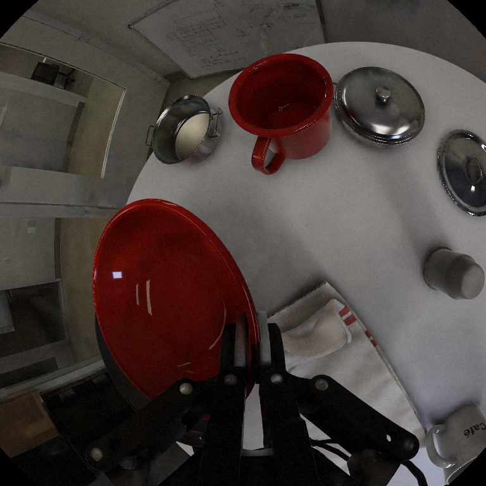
Compare the small shaker at <445, 262> and the red mug at <287, 121>: which is nearer the fingertips?
=> The closer one is the small shaker.
In which lateral direction, left or right, does the small steel pan at <360, 137> sit relative to the gripper?
=> From what I can see, right.
how far ahead of the gripper tips is the small steel pan at <360, 137> along its axis
=> Around 12.0 centimetres to go.
how far is the hand from the round steel lid at <364, 92> at the finger tips
=> Looks like 22.6 centimetres.
